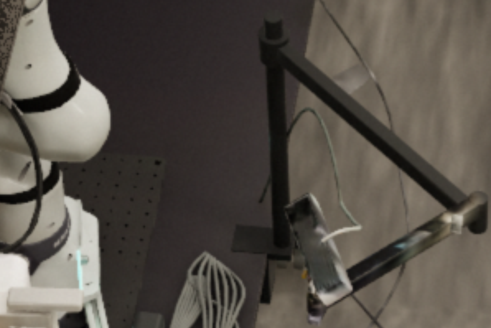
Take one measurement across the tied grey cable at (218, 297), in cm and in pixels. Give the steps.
Physical size ≈ 8.7 cm
Endpoints: (181, 293), (243, 300)
Apparent size = √((243 - 181)² + (300 - 293)²) = 62 px
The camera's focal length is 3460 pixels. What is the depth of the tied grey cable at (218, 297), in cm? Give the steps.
Depth = focal length · physical size / apparent size = 3460 · 8.7 / 62 = 485.5 cm
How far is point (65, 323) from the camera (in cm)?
465.7
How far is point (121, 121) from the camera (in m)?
4.96
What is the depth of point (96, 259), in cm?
468.3
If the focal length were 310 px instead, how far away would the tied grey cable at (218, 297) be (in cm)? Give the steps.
Depth = focal length · physical size / apparent size = 310 · 8.7 / 62 = 43.5 cm
